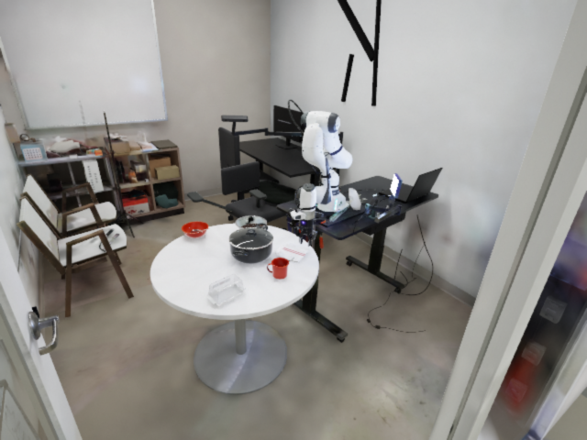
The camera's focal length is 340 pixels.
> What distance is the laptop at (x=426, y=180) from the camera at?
About 2.51 m.
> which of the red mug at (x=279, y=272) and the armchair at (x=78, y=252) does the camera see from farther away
The armchair.
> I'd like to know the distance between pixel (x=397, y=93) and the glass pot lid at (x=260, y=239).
About 1.88 m.
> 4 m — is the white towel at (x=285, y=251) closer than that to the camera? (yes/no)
Yes.
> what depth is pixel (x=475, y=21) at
About 2.26 m.
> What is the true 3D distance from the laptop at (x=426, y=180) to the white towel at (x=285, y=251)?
About 1.24 m.
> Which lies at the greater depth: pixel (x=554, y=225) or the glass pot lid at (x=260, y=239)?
The glass pot lid at (x=260, y=239).
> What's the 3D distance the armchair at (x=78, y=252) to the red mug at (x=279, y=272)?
About 1.72 m.
